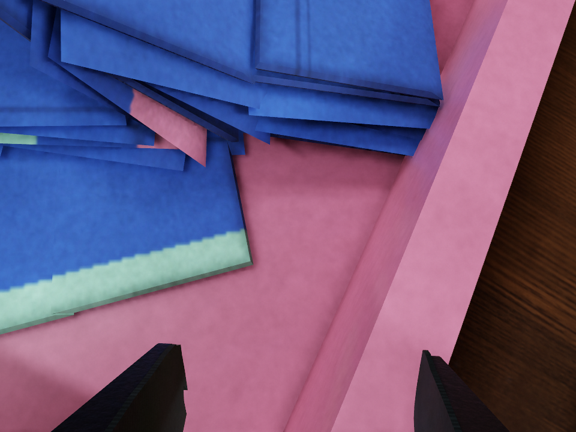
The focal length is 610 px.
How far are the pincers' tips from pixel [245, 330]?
5.2in.
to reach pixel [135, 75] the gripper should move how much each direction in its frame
Left: 2.2in; up: 0.7in; forward: 4.3in.
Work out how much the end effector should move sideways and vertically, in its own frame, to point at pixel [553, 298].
Right: 4.0in; down: 3.5in.
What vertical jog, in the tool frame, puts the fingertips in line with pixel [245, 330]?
Down: 3.1in.
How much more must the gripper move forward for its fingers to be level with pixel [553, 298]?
5.6in.
